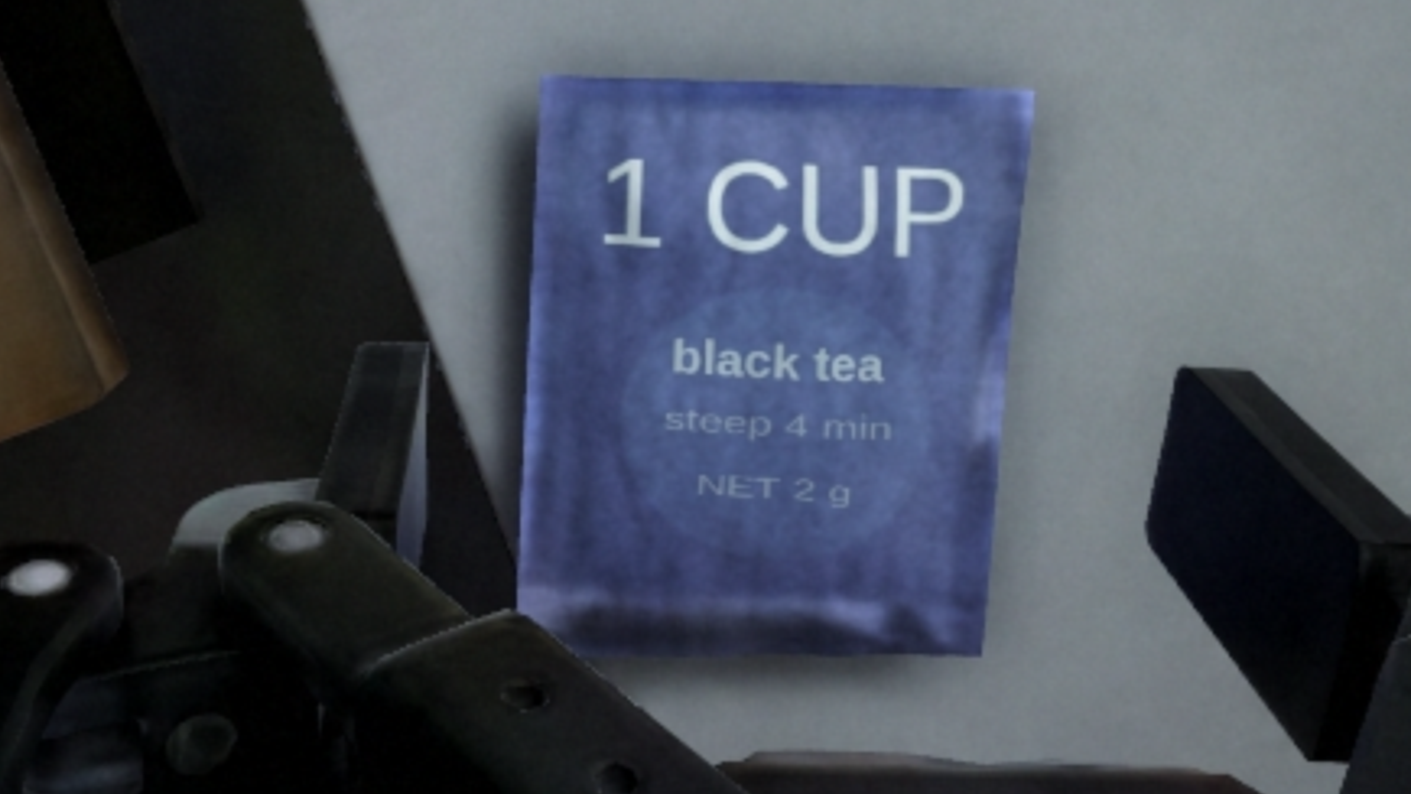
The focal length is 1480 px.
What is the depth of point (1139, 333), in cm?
20.2
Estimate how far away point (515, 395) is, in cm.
20.5
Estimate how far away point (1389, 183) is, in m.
0.198
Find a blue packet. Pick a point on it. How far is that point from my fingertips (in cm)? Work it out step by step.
Where the fingertips would meet: pixel (775, 395), depth: about 16.9 cm
Blue packet: pixel (739, 349), depth: about 19.6 cm
Forward = object depth - fingertip depth = 19.6 - 16.9 = 2.7 cm
Right of the fingertips: about 0.0 cm
Down from the fingertips: about -0.4 cm
Straight-line distance = sqrt(forward^2 + right^2 + down^2) = sqrt(2.7^2 + 0.0^2 + (-0.4)^2) = 2.7 cm
